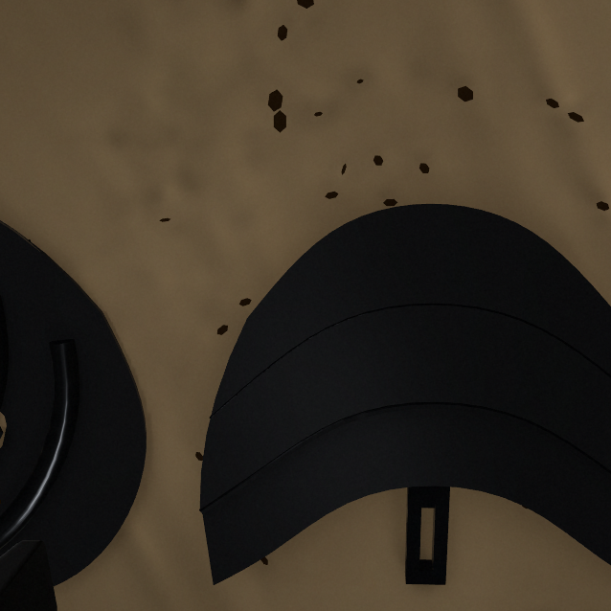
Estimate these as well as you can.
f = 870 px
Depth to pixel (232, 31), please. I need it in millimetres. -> Its depth is about 149 millimetres.
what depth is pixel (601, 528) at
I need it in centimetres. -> It's 13.8 centimetres away.
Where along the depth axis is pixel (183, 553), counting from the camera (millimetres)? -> I'd estimate 162 millimetres.
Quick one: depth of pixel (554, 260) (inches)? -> Close to 5.7 inches.
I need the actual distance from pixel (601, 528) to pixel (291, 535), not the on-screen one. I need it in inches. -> It comes to 1.9 inches.
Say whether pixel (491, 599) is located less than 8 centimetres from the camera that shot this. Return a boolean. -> False
